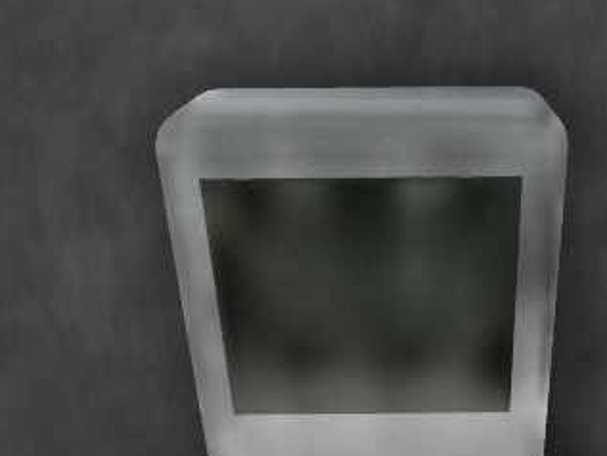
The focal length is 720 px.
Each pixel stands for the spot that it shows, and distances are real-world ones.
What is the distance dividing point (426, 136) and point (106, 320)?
76 mm

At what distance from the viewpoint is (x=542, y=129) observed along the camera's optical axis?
0.224ft

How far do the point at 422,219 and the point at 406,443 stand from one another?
0.092 ft

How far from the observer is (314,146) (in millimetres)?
71

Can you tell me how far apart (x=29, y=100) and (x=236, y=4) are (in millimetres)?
36

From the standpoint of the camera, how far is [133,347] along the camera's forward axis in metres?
0.13

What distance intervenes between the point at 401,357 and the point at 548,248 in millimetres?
20

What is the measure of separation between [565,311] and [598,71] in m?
0.04

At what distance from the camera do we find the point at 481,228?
0.07 metres

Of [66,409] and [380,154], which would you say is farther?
[66,409]

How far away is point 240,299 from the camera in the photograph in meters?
0.08

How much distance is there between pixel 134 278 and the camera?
123mm

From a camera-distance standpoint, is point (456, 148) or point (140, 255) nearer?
point (456, 148)

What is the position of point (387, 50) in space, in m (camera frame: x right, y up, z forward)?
(0.012, 0.025, 0.103)

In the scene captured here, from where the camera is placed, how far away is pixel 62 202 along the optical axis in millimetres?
123

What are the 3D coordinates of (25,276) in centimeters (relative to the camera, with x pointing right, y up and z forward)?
(-4.5, -0.8, 12.8)

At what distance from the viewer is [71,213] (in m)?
0.12

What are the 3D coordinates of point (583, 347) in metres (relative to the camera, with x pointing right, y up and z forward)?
(0.044, -0.019, 0.108)

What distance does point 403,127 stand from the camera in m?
0.07
